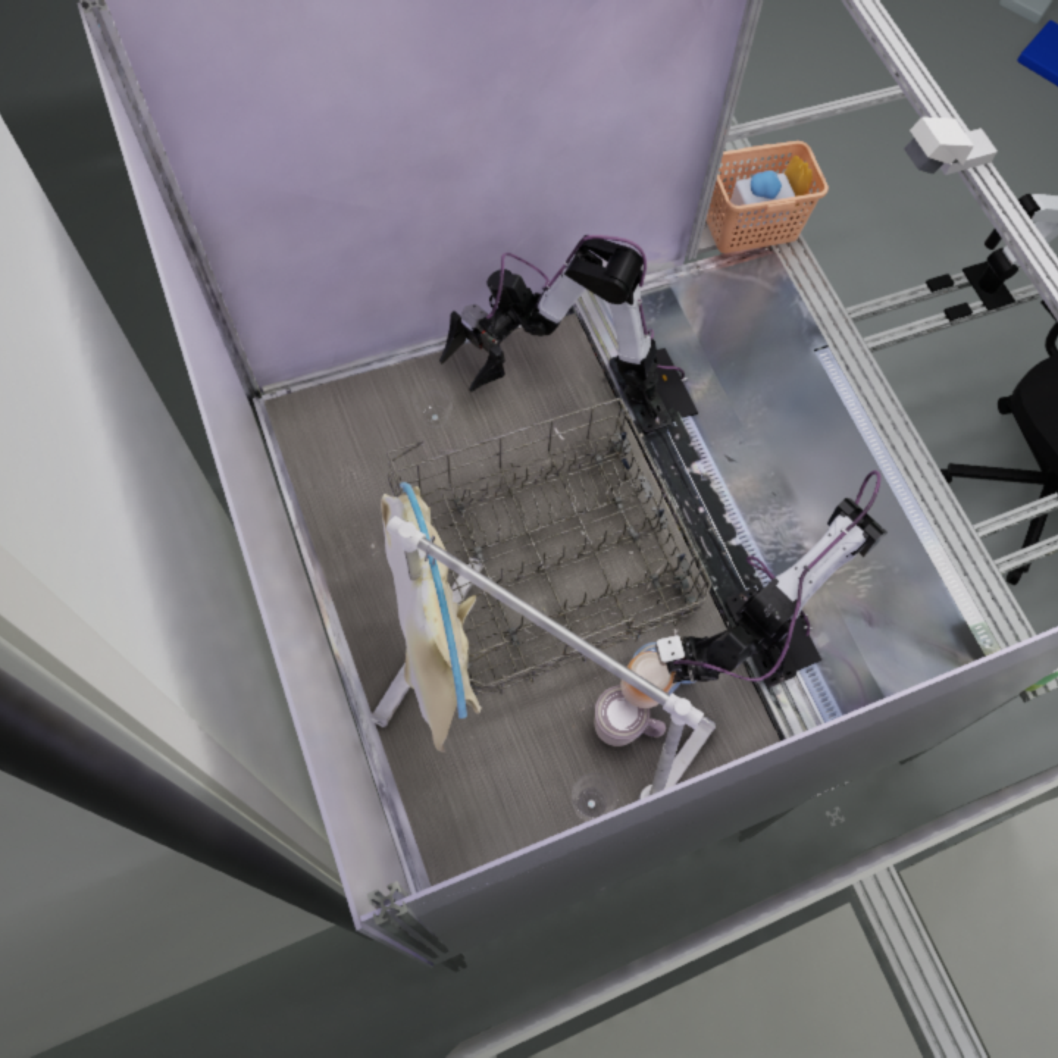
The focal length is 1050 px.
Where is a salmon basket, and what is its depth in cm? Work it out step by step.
Location: (728, 232)
Edge pixels: (757, 145), (774, 245)
Span in the image = sqrt((774 - 757)**2 + (245 - 145)**2) = 101 px
Actual span ~ 23.4 cm
Distance from the camera = focal length * actual span / span in the image = 1050 * 23.4 / 101 = 243.3 cm
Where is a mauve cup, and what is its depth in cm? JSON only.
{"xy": [616, 716], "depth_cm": 193.3}
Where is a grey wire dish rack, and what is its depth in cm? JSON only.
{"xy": [682, 563], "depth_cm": 208.2}
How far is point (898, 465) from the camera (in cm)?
233.7
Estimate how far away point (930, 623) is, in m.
2.185
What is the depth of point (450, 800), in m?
1.915
